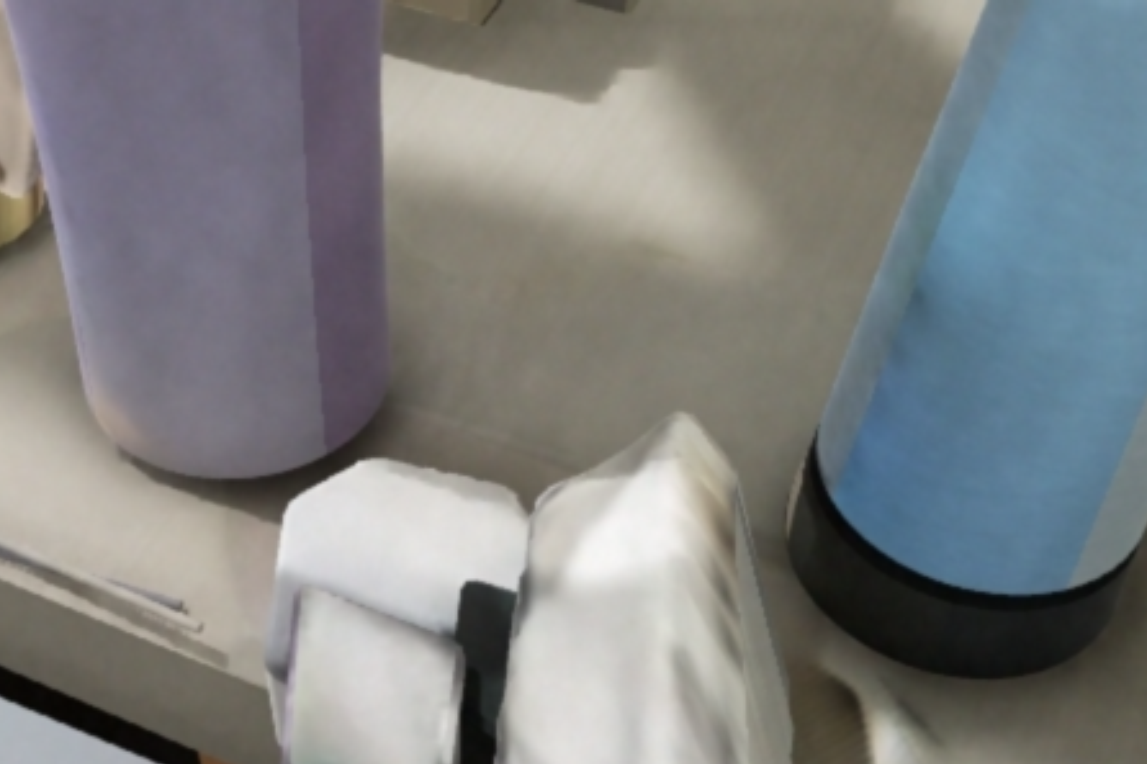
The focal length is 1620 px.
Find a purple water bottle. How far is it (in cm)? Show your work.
Position in the image: (279, 165)
Opposite edges: (56, 240), (385, 233)
Apparent span = √((385 − 56)² + (240 − 233)²) = 329 px
Real span ≈ 6.7 cm
Distance = focal length × real span / apparent span = 1620 × 6.7 / 329 = 33.0 cm
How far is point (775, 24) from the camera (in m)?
0.483
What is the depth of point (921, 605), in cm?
32.2
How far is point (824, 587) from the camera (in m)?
0.339
